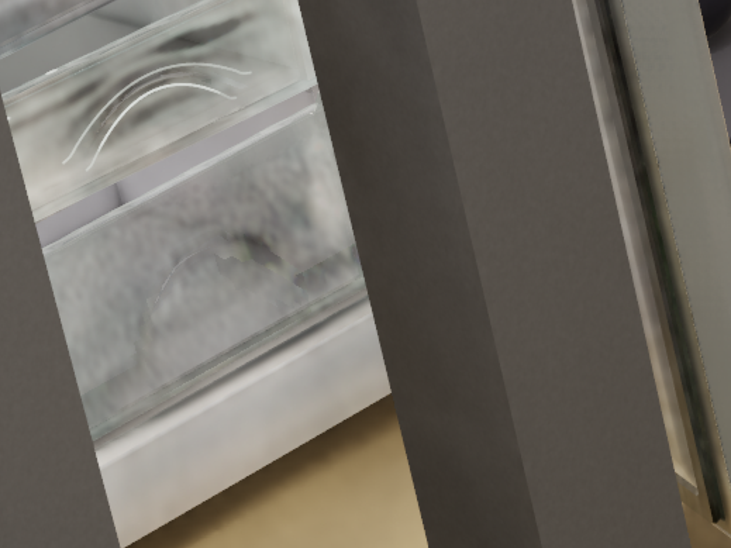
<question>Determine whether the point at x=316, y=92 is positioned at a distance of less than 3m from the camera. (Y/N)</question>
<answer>N.</answer>
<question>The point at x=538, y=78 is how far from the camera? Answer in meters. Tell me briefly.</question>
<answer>Its depth is about 3.87m.</answer>
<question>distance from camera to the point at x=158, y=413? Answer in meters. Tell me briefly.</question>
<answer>Approximately 4.46m.</answer>
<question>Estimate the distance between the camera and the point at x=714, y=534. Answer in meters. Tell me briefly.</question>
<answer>Somewhere near 4.27m.</answer>
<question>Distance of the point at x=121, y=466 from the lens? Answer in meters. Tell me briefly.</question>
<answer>Around 4.40m.</answer>
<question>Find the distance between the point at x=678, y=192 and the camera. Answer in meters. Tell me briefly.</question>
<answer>The point at x=678, y=192 sits about 4.01m away.</answer>
